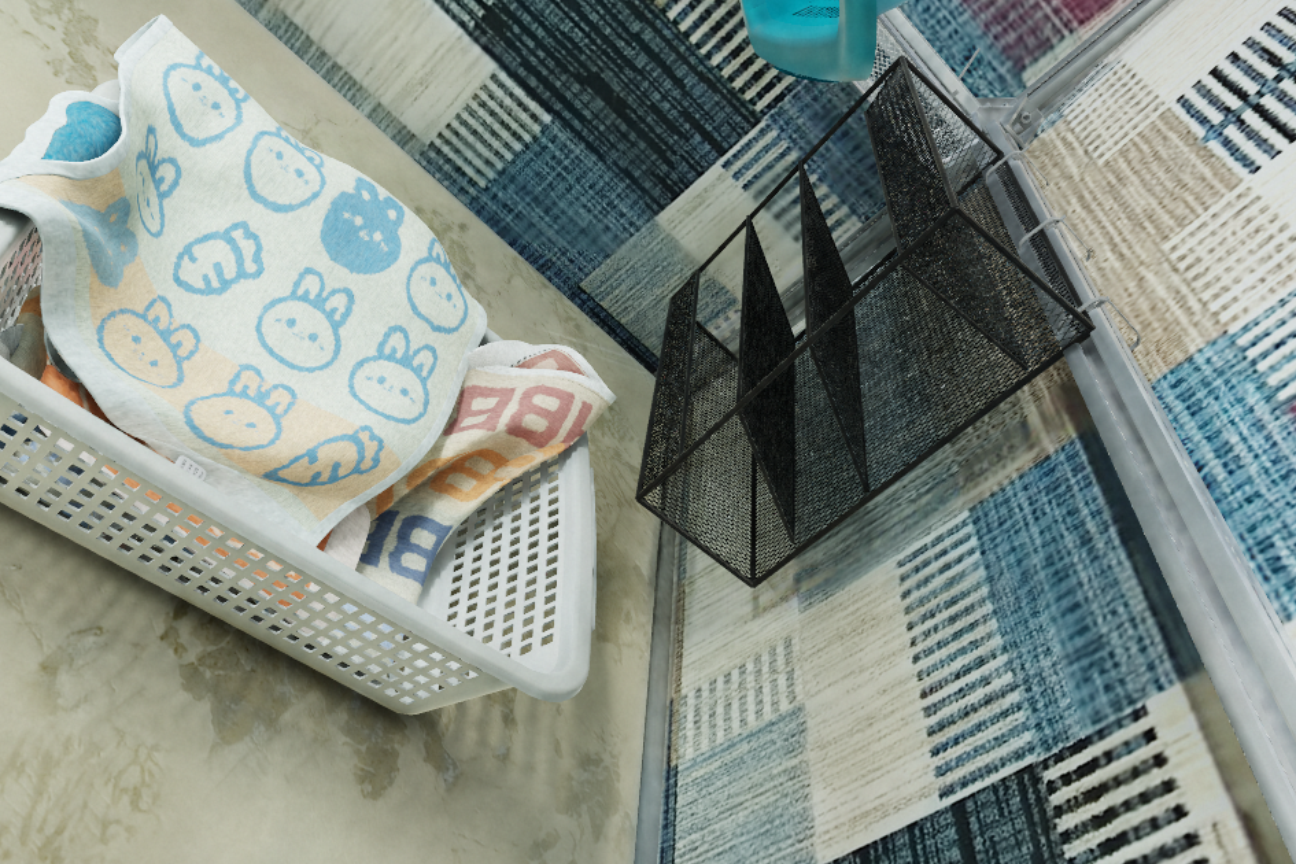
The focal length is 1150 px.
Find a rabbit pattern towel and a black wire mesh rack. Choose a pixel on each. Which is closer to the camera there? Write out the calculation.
Rabbit pattern towel: pixel (269, 320), depth ≈ 64.2 cm
Black wire mesh rack: pixel (827, 325), depth ≈ 72.3 cm
Comparison: 64.2 < 72.3
Closer to the camera: rabbit pattern towel
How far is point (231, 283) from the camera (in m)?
0.638
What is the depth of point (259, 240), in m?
0.651
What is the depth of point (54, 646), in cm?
51.1
